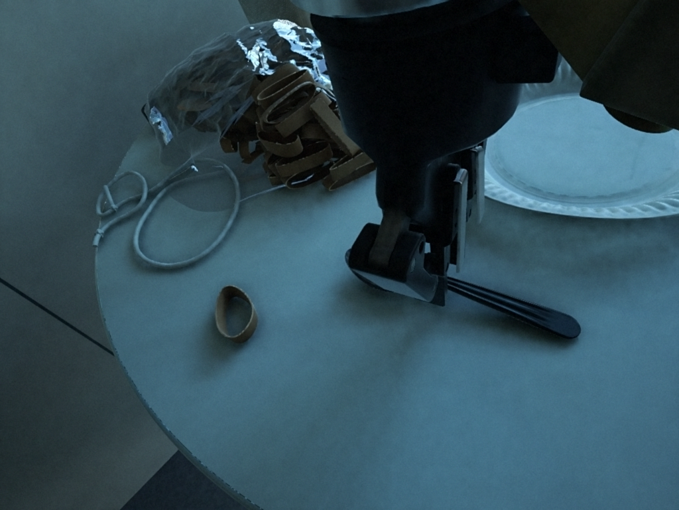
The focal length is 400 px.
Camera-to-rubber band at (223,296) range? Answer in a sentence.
The estimated depth of the rubber band at (223,296) from the camera is 309 mm.
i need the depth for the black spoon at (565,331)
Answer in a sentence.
The image puts the black spoon at (565,331) at a depth of 233 mm.
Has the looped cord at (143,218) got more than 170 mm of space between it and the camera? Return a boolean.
True
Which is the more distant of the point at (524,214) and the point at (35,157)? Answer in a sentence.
In this photo, of the point at (524,214) and the point at (35,157), the more distant one is the point at (35,157).
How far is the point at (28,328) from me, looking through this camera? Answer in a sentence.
Along the camera's viewing axis, the point at (28,328) is 863 mm out.
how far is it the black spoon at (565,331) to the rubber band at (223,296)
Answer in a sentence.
The rubber band at (223,296) lies at a distance from the black spoon at (565,331) of about 236 mm.
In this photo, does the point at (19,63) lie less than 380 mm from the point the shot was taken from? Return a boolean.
False
